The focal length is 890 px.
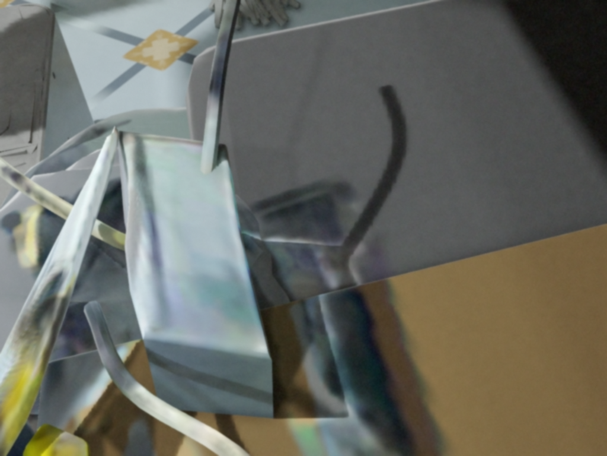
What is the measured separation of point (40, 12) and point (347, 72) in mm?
639

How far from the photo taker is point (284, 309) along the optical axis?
443mm

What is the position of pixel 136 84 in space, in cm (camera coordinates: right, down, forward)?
(-26.7, -22.9, 142.4)

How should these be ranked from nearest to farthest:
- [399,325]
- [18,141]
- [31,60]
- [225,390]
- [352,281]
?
1. [225,390]
2. [399,325]
3. [352,281]
4. [18,141]
5. [31,60]

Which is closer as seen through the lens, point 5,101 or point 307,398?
point 307,398

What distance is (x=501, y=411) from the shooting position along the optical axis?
0.383m

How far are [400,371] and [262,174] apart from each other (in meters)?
0.200

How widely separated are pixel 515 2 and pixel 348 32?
0.128 meters

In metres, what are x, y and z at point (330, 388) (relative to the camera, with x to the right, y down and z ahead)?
(0.012, 0.073, 0.406)

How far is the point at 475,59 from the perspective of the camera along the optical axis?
0.626 m

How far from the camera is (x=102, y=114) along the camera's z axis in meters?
1.377

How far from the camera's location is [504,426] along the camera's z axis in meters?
0.378

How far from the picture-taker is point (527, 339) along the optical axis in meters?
0.407

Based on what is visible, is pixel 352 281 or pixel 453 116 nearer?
pixel 352 281

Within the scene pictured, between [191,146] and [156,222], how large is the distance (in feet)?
0.179

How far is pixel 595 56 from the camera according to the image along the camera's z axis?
611 mm

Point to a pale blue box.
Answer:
(187, 241)

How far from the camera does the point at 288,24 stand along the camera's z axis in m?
1.495
